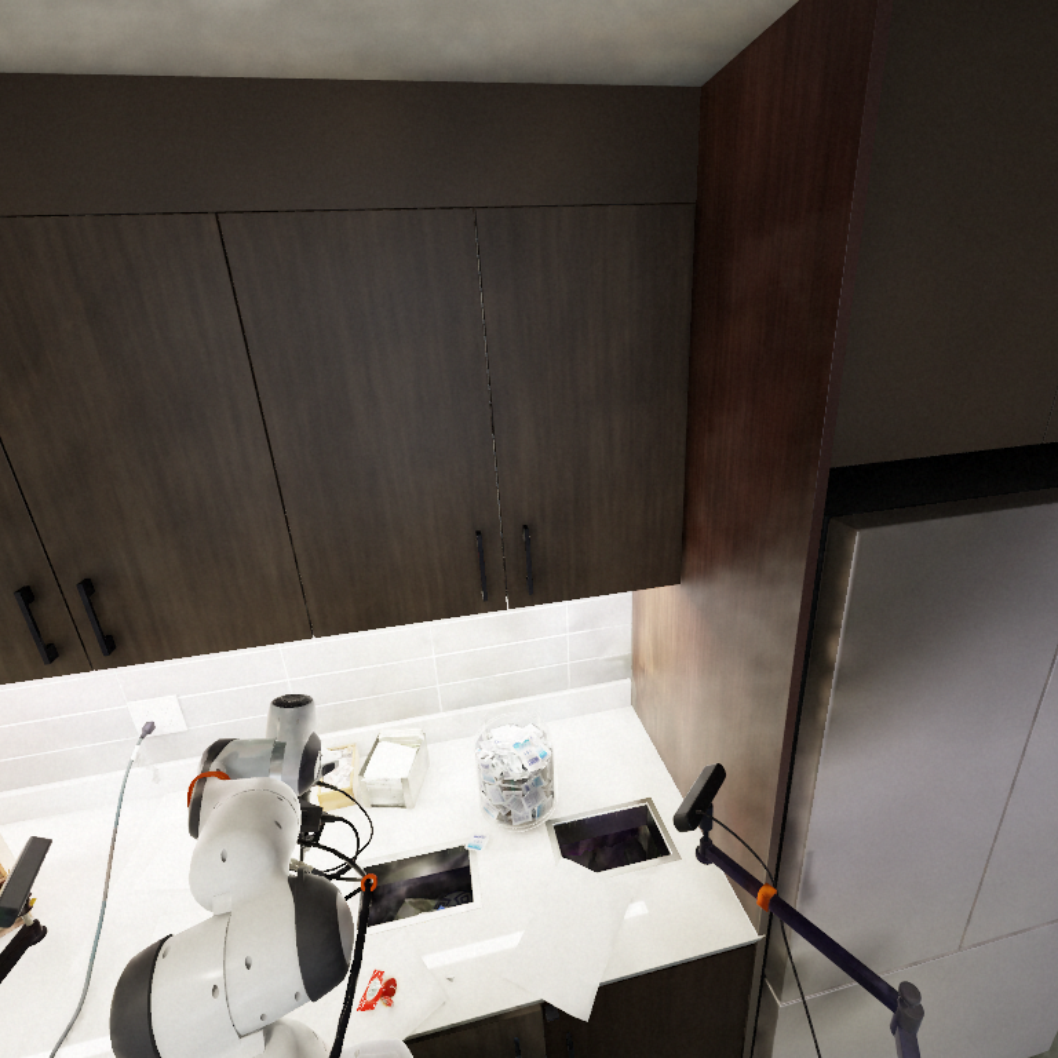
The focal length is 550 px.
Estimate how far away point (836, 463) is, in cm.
88.4
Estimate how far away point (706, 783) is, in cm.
97.4
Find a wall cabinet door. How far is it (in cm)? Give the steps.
Position in the image: (186, 558)
Edges: (65, 216), (167, 659)
Size in pixels = √((167 - 65)² + (659 - 216)²) = 455 px
Physical size ≈ 78.8 cm
Depth = focal length · physical size / size in pixels = 550 · 78.8 / 455 = 95.3 cm
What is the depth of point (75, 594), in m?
1.032
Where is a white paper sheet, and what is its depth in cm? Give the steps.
Position in the image: (582, 903)
Edges: (544, 999), (601, 874)
Size in pixels = √((601 - 544)² + (999 - 874)²) = 137 px
Physical size ≈ 27.3 cm
Depth = focal length · physical size / size in pixels = 550 · 27.3 / 137 = 109.6 cm
